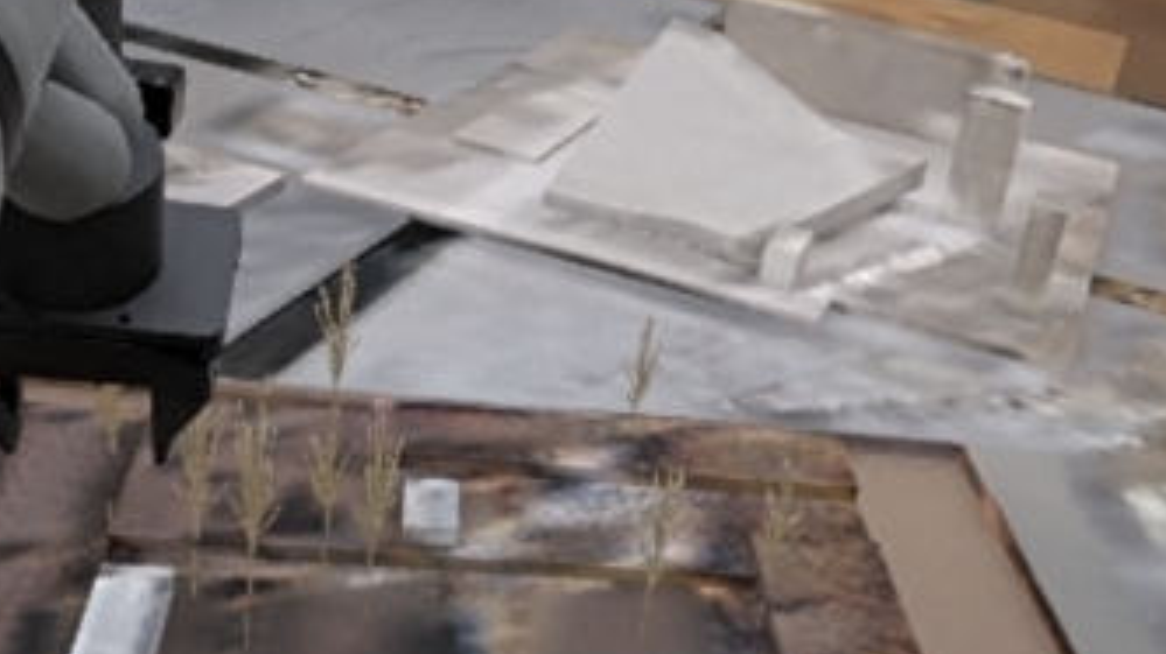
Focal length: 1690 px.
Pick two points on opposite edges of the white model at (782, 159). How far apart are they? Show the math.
True span ~ 58.2 cm
Edges: (467, 84), (1102, 237)
Span in the image = sqrt((1102 - 467)**2 + (237 - 84)**2) = 653 px
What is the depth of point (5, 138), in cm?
33.4
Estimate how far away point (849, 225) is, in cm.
137.4
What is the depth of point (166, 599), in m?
0.707
